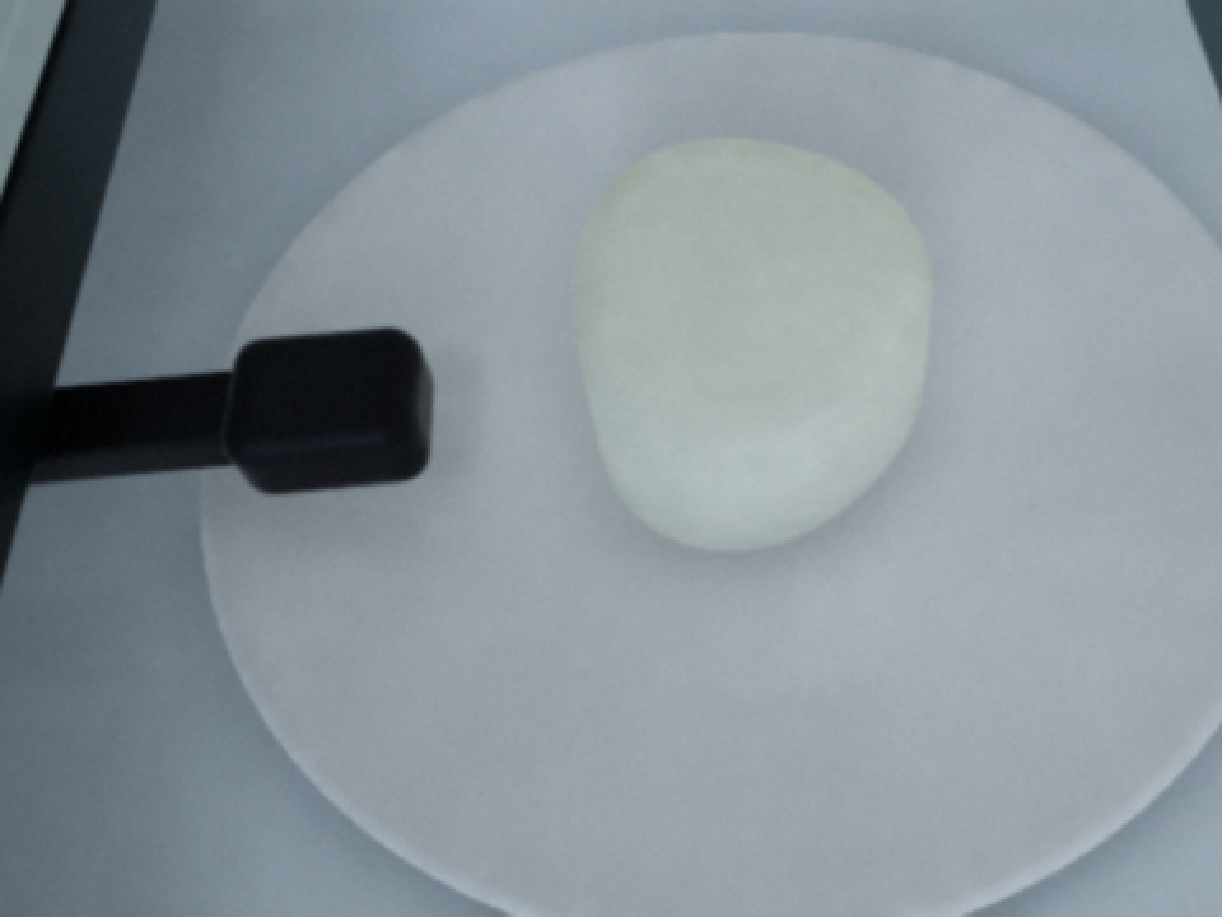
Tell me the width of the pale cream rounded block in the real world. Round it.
~5 centimeters

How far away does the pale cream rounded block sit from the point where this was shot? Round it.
~15 centimeters

